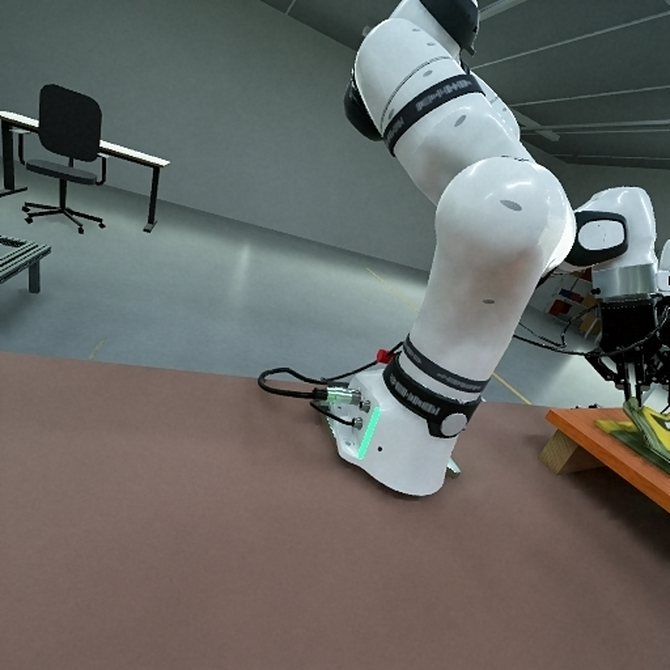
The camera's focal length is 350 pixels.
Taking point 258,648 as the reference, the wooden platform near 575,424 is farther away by 32.3 centimetres.
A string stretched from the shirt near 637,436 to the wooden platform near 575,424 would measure 13.6 centimetres.
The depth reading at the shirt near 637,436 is 62.2 centimetres.
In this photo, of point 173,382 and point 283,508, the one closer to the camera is point 283,508.
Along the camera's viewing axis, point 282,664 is 26.7 centimetres out.
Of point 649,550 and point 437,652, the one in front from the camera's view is point 437,652.
